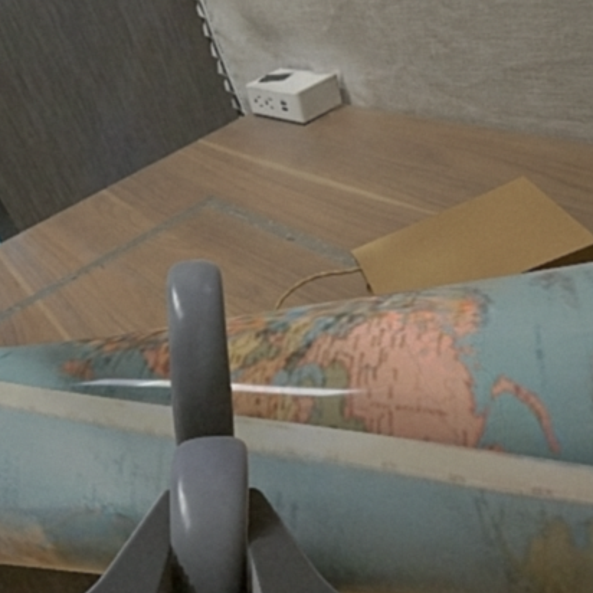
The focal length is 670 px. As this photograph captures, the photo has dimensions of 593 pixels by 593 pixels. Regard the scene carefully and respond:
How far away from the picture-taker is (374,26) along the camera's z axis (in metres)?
0.86

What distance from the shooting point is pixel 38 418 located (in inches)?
11.65

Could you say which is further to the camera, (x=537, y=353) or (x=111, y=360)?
(x=111, y=360)

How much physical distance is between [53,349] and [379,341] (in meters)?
0.19

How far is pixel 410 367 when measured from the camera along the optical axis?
0.997 feet

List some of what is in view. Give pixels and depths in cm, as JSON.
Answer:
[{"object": "white box", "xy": [320, 95], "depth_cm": 96.5}, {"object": "scissors", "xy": [216, 452], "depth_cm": 9.4}]

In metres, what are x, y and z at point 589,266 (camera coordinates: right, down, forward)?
(0.140, -0.013, 0.340)

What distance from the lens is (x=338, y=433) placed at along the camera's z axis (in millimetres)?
252

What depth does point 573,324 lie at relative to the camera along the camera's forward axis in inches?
11.77

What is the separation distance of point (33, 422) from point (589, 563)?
9.20 inches

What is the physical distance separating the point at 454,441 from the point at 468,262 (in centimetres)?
22.8

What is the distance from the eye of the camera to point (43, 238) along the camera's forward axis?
2.938 feet

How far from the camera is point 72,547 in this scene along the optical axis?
1.052 ft

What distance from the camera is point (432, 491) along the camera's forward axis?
0.810 feet

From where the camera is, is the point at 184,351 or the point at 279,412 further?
the point at 279,412

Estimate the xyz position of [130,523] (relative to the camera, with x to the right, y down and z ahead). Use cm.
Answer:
(-7.6, 10.5, 29.8)

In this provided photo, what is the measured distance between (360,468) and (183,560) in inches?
6.97

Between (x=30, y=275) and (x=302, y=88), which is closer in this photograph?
(x=30, y=275)
